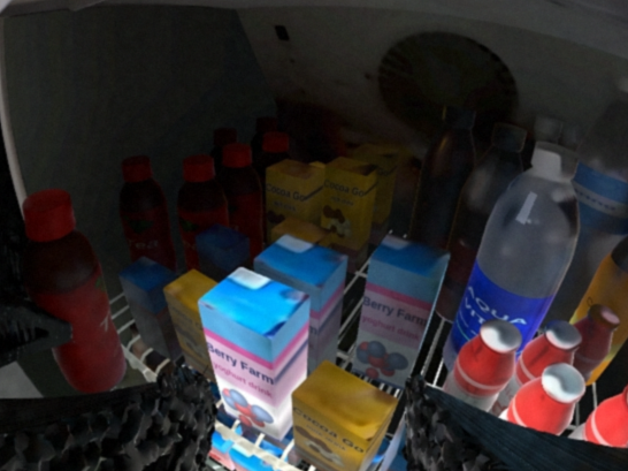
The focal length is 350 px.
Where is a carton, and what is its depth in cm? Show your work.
Pixel: (388, 331)
Opposite edges: (363, 301), (430, 322)
Apparent span = √((430 − 363)² + (322 − 301)²) = 70 px
Physical span ≈ 4.7 cm
Depth = focal length × physical span ÷ apparent span = 350 × 4.7 ÷ 70 = 23.5 cm
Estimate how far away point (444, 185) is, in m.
0.31
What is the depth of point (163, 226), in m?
0.31
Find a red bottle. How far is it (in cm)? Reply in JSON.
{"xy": [82, 293], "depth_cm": 14.2}
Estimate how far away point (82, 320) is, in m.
0.14
